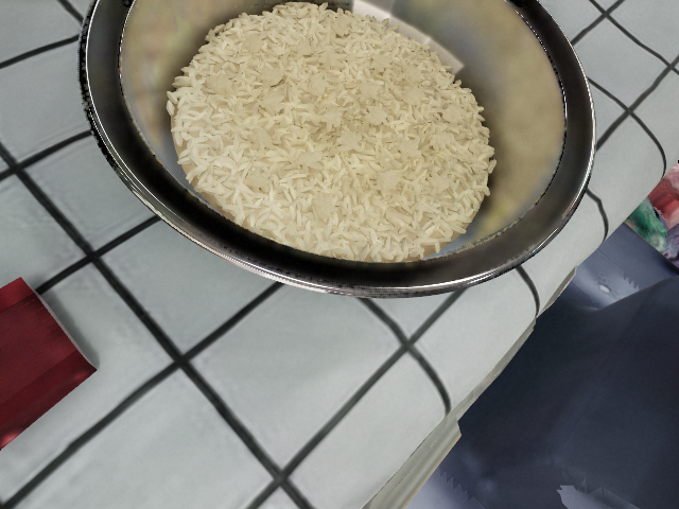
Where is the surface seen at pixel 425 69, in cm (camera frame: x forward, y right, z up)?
(15.7, 2.9, 6.3)

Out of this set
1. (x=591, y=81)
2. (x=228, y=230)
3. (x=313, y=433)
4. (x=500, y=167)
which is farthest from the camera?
(x=591, y=81)

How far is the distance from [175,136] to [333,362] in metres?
0.074

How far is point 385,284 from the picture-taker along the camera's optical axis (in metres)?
0.094

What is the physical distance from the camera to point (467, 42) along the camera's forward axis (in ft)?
0.521

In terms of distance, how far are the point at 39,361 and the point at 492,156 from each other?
13.9 cm

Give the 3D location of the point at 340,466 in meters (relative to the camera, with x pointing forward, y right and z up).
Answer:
(0.115, 0.000, -0.053)

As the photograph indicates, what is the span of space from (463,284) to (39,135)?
13.3 centimetres

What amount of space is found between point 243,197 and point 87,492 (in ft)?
0.249

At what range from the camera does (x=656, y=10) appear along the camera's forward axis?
0.221m

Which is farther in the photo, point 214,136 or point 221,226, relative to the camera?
point 214,136

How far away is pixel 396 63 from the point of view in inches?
6.15

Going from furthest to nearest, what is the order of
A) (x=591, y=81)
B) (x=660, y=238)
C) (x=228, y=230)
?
(x=660, y=238) → (x=591, y=81) → (x=228, y=230)

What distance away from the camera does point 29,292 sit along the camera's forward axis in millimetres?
111

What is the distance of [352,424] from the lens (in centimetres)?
11.9

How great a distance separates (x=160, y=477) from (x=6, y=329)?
0.162 ft

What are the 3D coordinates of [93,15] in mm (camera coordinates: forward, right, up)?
(108, -57, 56)

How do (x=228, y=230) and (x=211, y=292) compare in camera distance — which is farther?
(x=211, y=292)

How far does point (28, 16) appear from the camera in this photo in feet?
0.528

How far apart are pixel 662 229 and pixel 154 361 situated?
2.645ft

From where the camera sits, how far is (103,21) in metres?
0.109

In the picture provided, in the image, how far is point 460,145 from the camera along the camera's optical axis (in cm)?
14.4

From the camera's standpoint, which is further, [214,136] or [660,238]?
[660,238]
